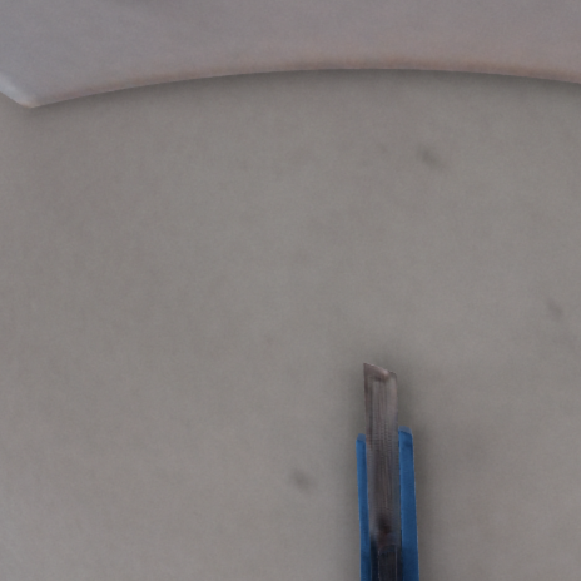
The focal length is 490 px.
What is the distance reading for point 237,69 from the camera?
6.65 inches

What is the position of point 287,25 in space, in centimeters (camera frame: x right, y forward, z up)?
(-0.4, 14.0, 8.3)

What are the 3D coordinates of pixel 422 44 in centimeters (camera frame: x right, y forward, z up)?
(3.9, 14.2, 8.1)

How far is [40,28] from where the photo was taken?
136 millimetres

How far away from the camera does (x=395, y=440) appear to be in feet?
0.457

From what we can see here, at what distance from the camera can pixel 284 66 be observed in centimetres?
16.6

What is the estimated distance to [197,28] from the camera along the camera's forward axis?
14.2 cm

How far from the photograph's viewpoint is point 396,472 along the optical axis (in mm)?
138

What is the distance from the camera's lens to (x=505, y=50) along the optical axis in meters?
0.137

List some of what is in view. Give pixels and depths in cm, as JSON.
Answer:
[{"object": "blue box cutter", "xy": [393, 471], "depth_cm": 13.9}]

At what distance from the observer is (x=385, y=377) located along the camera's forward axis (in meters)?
0.142

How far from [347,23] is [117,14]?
0.072m
